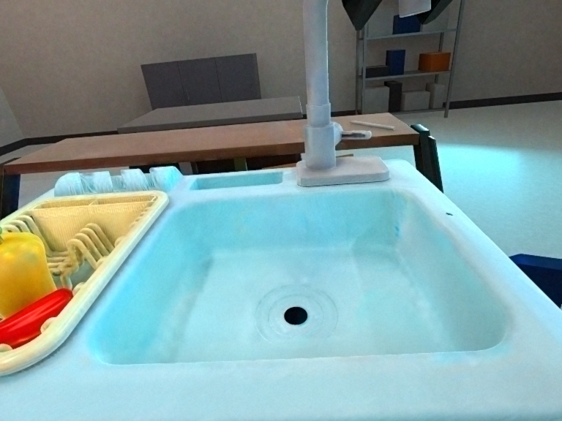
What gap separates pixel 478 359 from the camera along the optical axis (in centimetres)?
12.6

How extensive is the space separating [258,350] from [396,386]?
0.356 ft

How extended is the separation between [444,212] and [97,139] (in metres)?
0.580

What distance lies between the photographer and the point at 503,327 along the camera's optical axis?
146 millimetres

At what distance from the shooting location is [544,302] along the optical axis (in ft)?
0.485

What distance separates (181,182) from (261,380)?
244mm

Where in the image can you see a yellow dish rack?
(120, 233)

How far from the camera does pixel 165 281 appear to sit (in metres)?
0.243

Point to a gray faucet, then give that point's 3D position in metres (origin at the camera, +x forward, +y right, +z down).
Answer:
(349, 173), at (0.288, 0.062, -0.033)

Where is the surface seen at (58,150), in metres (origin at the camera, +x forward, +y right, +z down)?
(0.520, -0.364, -0.097)

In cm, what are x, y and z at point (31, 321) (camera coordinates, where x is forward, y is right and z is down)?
(20.0, -15.7, 7.0)

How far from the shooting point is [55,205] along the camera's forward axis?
0.965ft

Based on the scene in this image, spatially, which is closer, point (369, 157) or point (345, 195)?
point (345, 195)

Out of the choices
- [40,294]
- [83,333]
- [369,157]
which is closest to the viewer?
[83,333]

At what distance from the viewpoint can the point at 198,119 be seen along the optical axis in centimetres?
133.1

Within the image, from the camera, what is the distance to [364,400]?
11.5 cm

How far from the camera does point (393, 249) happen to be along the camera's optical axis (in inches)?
11.39

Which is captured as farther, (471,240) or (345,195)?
(345,195)

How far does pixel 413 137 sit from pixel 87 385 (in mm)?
429
